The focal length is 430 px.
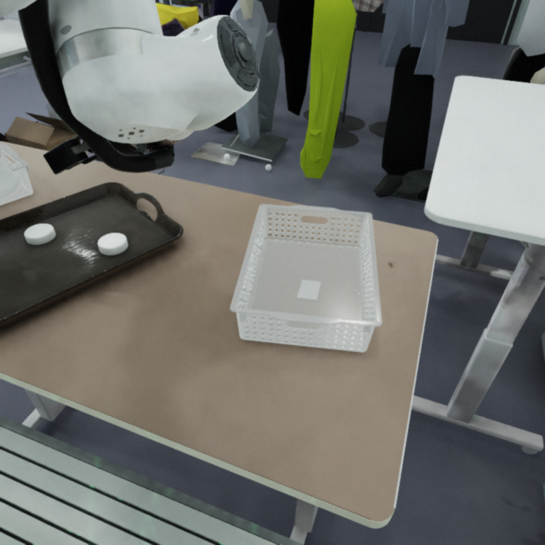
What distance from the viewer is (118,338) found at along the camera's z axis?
66.0cm

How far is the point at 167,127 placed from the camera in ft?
1.307

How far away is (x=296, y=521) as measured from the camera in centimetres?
120.1

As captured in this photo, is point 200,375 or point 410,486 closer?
point 200,375

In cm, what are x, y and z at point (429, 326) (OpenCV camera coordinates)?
(69.9, 23.8, 192.2)

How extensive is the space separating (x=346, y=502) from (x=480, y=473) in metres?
1.181

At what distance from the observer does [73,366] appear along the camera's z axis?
619 mm

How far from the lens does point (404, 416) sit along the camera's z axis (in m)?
0.566

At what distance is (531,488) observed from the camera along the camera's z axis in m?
1.383

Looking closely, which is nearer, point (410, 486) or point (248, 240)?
point (248, 240)

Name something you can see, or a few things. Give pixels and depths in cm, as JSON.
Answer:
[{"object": "white plastic basket", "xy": [285, 304], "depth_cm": 72.0}]

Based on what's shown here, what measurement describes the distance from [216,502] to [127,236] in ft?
3.032

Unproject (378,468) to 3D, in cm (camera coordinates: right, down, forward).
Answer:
(12.6, 23.2, 51.2)

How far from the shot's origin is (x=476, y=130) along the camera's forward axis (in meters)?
1.313

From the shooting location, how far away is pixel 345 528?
1285 mm

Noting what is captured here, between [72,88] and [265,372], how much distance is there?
421mm

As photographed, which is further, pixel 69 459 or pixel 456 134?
pixel 456 134

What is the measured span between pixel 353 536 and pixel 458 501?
0.357 metres
